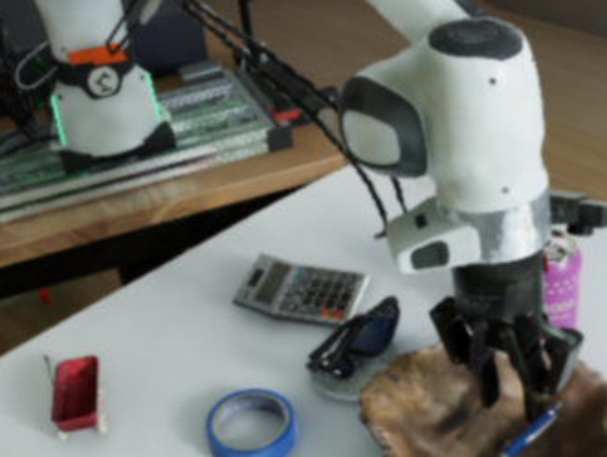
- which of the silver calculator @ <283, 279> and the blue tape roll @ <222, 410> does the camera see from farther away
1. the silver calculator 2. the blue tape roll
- 1. the silver calculator
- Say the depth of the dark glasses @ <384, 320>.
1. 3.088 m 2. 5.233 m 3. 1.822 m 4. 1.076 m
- 4. 1.076 m
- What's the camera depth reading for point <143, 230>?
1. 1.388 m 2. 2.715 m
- 1. 1.388 m
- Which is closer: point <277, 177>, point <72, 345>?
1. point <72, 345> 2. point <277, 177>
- 1. point <72, 345>
